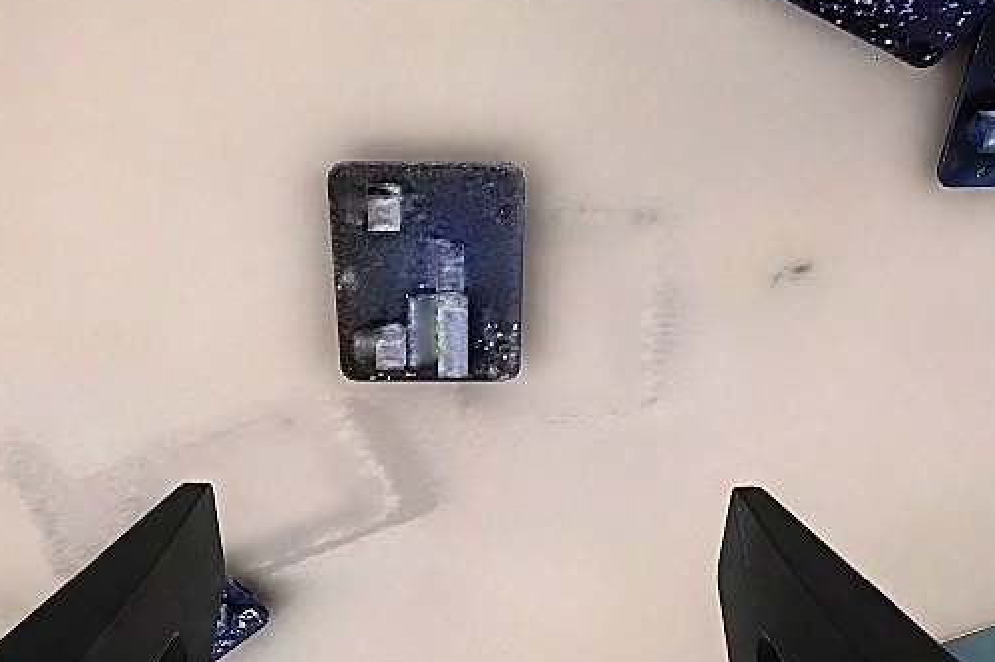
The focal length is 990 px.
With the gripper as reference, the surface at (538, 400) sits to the right.
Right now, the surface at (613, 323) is 8.3 centimetres from the gripper tips.
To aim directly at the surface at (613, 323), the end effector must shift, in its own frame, down.
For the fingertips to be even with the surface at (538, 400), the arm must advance 7.4 centimetres.
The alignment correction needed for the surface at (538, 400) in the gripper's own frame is 1.2 centimetres right and 4.3 centimetres down.
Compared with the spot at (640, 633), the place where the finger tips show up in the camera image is higher.
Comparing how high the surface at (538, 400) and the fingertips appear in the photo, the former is higher.
